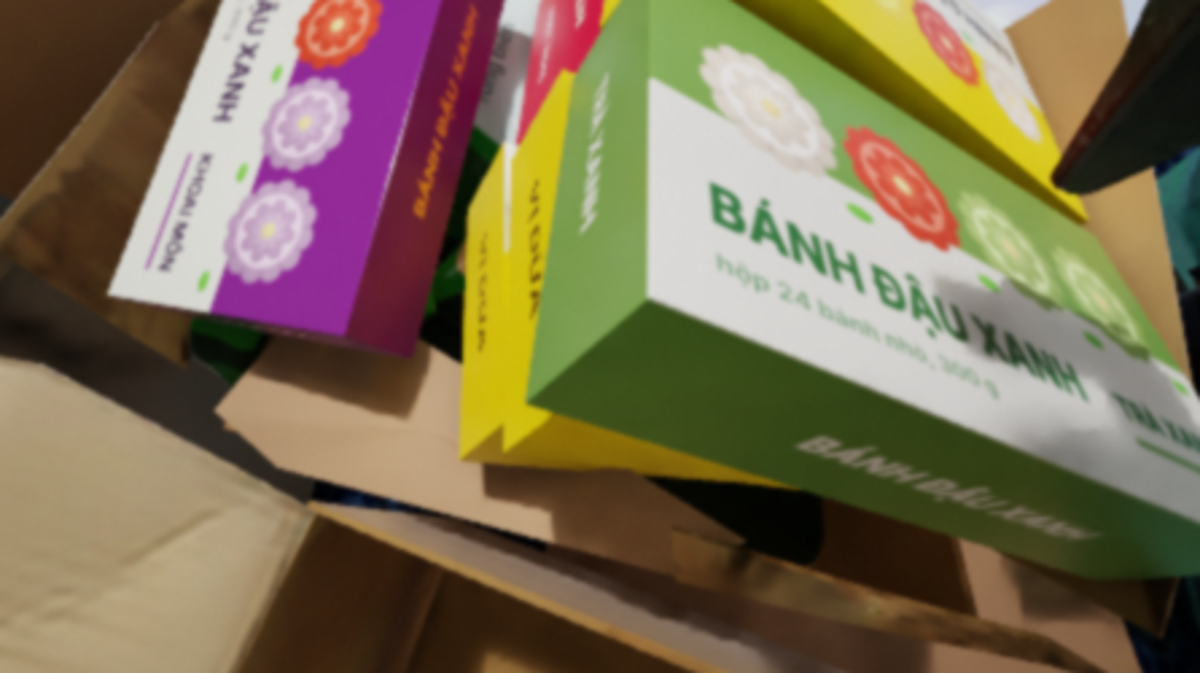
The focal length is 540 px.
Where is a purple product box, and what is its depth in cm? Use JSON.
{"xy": [318, 57], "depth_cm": 25.3}
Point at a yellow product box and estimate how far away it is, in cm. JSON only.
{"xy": [488, 356], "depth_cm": 21.1}
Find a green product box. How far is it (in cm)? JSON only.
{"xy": [916, 340], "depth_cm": 12.1}
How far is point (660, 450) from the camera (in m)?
0.175
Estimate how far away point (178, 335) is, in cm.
29.1
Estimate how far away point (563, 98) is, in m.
0.198
